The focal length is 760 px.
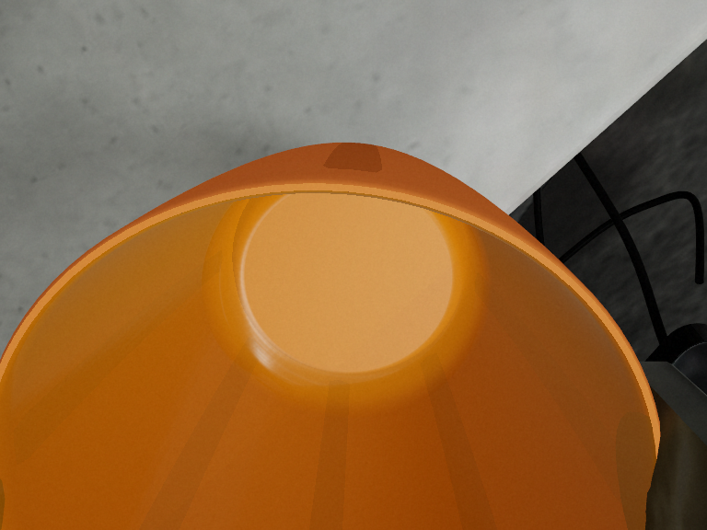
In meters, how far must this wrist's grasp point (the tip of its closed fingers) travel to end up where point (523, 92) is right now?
0.117

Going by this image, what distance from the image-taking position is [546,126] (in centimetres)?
19.7

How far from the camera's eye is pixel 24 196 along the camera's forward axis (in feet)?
0.682

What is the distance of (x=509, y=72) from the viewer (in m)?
0.192

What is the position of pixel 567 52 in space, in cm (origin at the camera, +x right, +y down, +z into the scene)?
(5.4, -5.3, 19.0)

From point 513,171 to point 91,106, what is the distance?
111mm

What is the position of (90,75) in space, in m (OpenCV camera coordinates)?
(-0.066, -0.048, 0.195)

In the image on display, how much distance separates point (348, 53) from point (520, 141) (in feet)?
0.165

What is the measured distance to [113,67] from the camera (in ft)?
0.637

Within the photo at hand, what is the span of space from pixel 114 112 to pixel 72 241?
3.9 centimetres

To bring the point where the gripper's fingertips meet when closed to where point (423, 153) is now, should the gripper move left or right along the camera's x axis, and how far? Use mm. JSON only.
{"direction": "right", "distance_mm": 22}

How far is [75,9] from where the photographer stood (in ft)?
0.619

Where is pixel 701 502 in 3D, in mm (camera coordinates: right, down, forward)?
(33, 23, 72)

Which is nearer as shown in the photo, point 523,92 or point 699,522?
point 699,522

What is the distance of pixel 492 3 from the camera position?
0.186m

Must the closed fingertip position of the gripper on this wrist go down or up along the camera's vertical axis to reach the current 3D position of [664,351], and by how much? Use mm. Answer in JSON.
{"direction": "down", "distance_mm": 23}

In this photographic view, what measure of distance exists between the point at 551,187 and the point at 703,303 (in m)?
0.321

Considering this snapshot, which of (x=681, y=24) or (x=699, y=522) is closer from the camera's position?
(x=699, y=522)

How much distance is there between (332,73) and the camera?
193 mm

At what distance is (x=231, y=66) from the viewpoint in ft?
0.634

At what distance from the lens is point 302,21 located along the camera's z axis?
0.189 m

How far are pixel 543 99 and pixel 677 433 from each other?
13.2cm

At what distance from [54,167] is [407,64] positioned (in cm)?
9.7

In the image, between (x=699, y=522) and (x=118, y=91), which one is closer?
(x=699, y=522)

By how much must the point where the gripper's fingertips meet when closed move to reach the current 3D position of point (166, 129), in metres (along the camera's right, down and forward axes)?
(-0.045, -0.057, 0.090)
